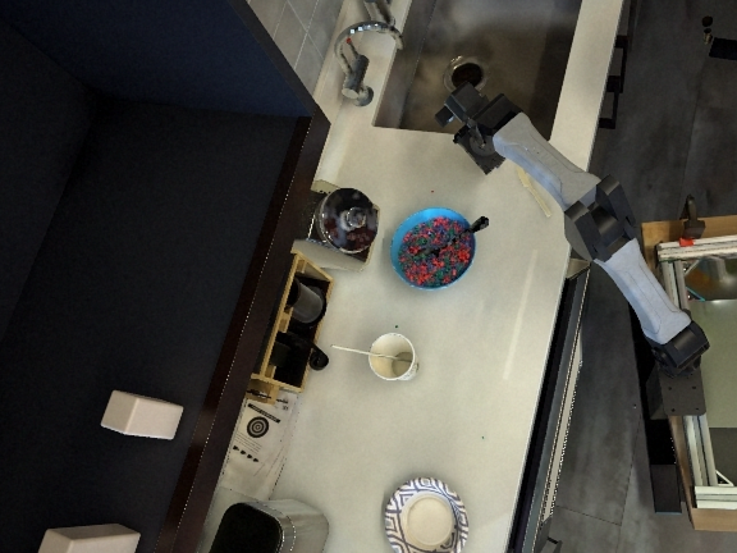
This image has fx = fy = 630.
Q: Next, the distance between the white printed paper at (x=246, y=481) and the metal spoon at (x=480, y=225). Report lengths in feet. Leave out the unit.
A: 2.3
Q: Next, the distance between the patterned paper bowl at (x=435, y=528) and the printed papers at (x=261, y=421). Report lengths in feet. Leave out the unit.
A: 1.4
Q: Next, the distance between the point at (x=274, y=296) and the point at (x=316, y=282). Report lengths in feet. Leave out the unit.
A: 2.1
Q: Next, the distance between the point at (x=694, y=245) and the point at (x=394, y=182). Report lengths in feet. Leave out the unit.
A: 2.1
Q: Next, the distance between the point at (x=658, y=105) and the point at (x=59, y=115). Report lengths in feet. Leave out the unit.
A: 6.5
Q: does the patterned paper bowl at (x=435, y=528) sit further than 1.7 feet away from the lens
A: yes
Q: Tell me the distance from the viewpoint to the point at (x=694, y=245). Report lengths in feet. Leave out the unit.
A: 4.1
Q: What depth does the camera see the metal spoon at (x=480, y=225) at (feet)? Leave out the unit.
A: 4.0
